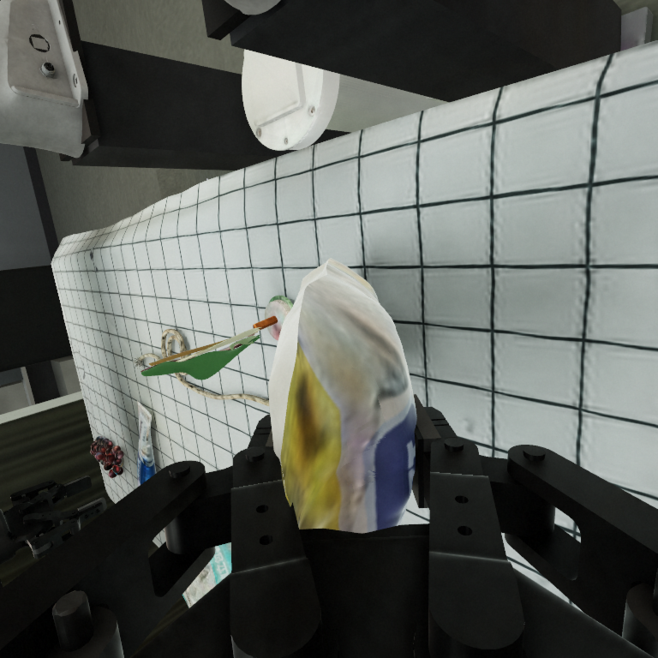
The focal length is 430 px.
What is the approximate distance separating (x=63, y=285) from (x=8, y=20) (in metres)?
0.514

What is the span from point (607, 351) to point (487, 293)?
68 millimetres

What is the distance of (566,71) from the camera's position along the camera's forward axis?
20.5 centimetres

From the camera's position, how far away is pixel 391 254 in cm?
29.5

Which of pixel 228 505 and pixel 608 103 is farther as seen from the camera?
pixel 608 103

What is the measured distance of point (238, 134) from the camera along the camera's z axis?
2.570 ft

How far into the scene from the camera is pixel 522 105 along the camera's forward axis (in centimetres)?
22.0

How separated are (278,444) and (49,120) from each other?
0.694 metres

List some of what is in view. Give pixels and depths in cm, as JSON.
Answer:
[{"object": "rope", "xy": [230, 396], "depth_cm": 49.2}]

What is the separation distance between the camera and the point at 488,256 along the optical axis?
24.7cm

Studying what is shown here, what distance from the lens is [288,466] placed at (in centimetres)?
7.9

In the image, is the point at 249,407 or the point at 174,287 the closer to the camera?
the point at 249,407

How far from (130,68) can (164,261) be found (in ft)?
1.096

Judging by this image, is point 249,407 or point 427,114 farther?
point 249,407

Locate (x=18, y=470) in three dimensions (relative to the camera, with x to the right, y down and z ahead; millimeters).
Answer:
(-871, 398, 1197)

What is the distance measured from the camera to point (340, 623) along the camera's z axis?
65mm

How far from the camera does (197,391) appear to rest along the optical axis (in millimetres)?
551

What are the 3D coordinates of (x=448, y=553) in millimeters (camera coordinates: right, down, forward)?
(19, 36, 69)
